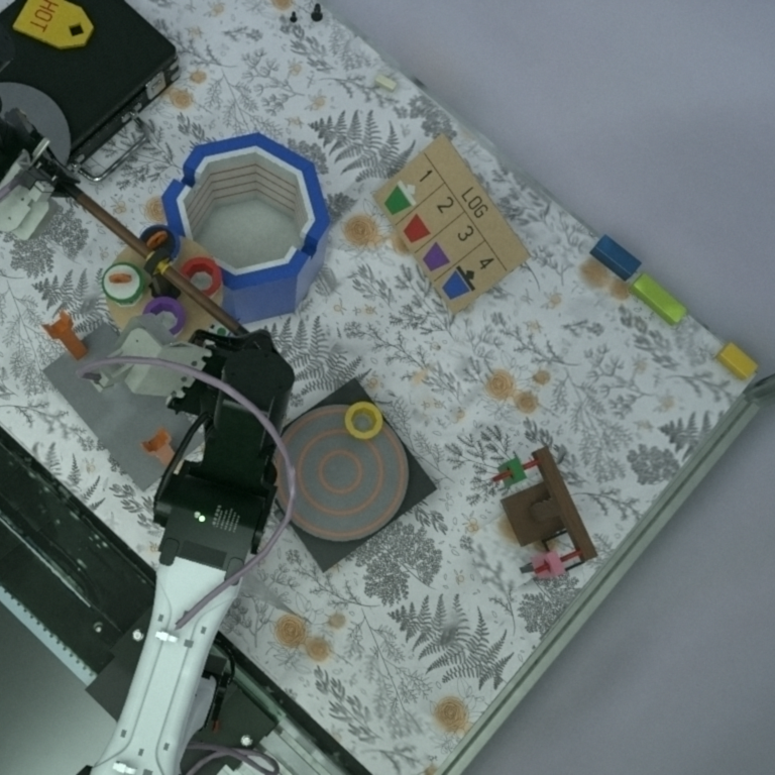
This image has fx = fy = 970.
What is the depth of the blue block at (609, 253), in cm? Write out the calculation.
True size ≈ 6.3 cm
Edges: (596, 243), (634, 273)
Apparent size = √((634 − 596)² + (273 − 243)²) = 48 px
Distance = focal length × true size / apparent size = 970 × 6.3 / 48 = 127.3 cm
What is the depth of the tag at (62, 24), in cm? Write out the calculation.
True size ≈ 9.4 cm
Edges: (23, 8), (89, 36)
Apparent size = √((89 − 23)² + (36 − 8)²) = 72 px
Distance = focal length × true size / apparent size = 970 × 9.4 / 72 = 126.6 cm
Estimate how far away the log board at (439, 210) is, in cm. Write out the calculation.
True size ≈ 19.7 cm
Edges: (407, 164), (493, 286)
Apparent size = √((493 − 407)² + (286 − 164)²) = 149 px
Distance = focal length × true size / apparent size = 970 × 19.7 / 149 = 128.2 cm
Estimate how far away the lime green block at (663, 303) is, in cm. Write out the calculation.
True size ≈ 7.7 cm
Edges: (635, 279), (680, 318)
Apparent size = √((680 − 635)² + (318 − 279)²) = 60 px
Distance = focal length × true size / apparent size = 970 × 7.7 / 60 = 124.5 cm
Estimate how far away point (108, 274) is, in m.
1.027
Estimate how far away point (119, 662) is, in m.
1.145
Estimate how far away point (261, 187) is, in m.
1.235
